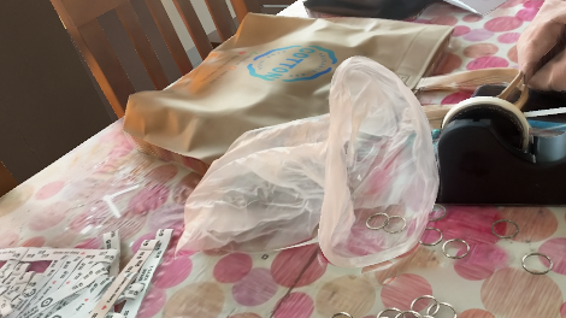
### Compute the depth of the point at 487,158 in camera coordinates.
52.2 cm.

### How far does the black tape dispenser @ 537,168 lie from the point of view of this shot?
50.9 cm.

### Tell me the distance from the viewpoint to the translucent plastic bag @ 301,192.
51.9 cm.

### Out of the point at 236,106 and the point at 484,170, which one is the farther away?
The point at 236,106.

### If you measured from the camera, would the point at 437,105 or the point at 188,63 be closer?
The point at 437,105.

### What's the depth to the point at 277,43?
89.3 cm.

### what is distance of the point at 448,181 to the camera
54.8 cm.

